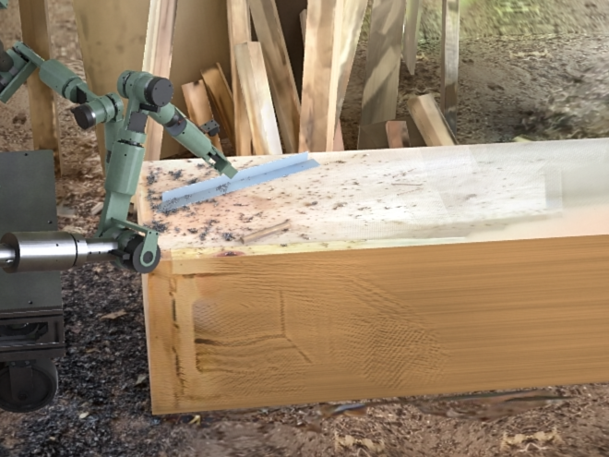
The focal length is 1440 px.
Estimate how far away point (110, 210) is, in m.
2.75
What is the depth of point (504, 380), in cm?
315.1
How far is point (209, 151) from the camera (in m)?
2.94
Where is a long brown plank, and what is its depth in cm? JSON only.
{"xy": [277, 73], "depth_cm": 371.9}
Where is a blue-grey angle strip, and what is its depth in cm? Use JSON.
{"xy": [280, 170], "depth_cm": 310.1}
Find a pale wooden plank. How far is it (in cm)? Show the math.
Location: (249, 63)
Edges: (244, 101), (271, 96)
Size in the image = √((271 − 244)² + (101 − 96)²) = 27 px
True size ≈ 7.1 cm
Depth = focal length × true size ÷ size in the image = 1440 × 7.1 ÷ 27 = 378.7 cm
